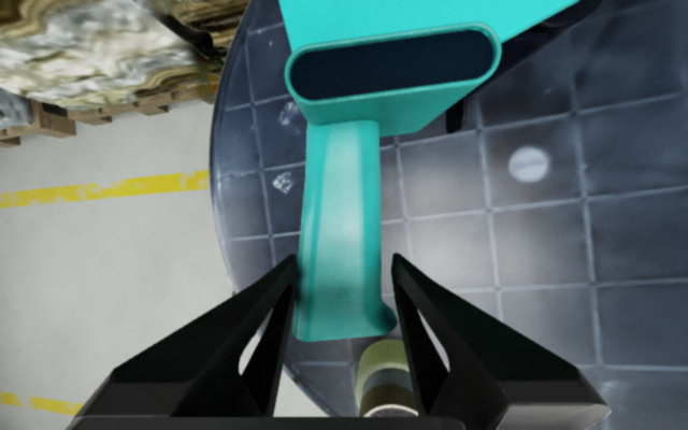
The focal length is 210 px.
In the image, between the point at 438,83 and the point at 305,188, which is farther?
the point at 305,188

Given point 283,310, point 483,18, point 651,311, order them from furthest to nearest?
point 651,311, point 283,310, point 483,18

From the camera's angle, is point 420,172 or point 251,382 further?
point 420,172

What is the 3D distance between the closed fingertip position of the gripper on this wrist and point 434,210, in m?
0.208

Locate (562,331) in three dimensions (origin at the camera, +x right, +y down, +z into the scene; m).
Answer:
(0.271, 0.145, 0.263)

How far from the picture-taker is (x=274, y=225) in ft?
1.077

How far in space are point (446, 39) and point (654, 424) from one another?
486 mm

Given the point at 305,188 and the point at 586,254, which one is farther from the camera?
the point at 586,254

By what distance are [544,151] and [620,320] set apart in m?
0.220

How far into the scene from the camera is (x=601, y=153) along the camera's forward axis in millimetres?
247

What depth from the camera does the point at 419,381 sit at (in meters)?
0.082

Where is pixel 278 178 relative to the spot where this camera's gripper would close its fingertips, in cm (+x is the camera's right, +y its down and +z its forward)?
(-9.9, -8.1, 20.5)

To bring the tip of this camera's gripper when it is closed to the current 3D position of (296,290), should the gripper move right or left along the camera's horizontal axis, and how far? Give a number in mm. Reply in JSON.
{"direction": "left", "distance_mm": 26}

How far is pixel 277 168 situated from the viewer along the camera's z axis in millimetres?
322

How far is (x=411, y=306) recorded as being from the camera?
0.325 feet

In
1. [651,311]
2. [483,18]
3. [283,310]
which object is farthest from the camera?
[651,311]

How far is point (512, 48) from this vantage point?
0.076 meters

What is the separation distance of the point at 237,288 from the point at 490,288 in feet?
1.228

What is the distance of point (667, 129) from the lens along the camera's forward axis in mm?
234

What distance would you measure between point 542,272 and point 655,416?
0.205 m

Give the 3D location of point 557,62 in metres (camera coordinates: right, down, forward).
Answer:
(0.252, -0.180, 0.250)

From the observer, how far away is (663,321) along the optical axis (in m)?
0.243

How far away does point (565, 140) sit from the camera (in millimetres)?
252

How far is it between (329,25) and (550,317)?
379 mm

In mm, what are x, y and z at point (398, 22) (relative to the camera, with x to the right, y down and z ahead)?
(17, -60, 66)

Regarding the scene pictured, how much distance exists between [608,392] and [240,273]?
0.512m

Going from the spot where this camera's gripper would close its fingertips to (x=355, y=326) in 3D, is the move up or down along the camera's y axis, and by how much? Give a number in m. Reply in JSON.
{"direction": "down", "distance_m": 0.028}
